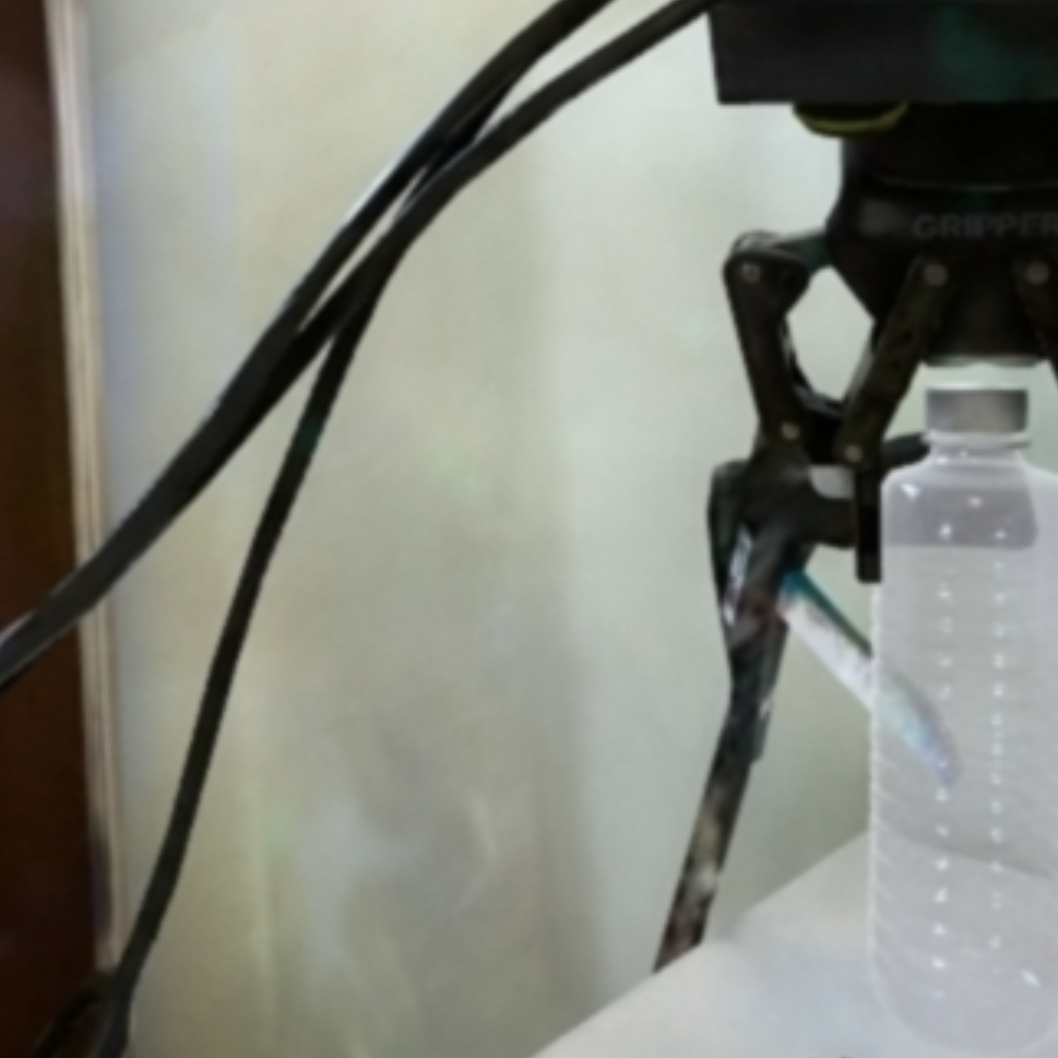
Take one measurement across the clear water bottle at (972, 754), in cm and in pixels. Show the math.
True size: about 17.4 cm
Edges: (969, 1054), (977, 435)
Size in pixels = sqrt((977 - 969)^2 + (1054 - 435)^2) = 619 px
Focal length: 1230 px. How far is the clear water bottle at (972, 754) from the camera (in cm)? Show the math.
Depth = focal length * true size / size in pixels = 1230 * 17.4 / 619 = 34.6 cm
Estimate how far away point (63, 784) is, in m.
1.272
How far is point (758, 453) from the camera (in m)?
0.486
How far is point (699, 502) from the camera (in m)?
0.750
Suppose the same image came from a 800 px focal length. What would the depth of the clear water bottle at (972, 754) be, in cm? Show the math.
Depth = focal length * true size / size in pixels = 800 * 17.4 / 619 = 22.5 cm
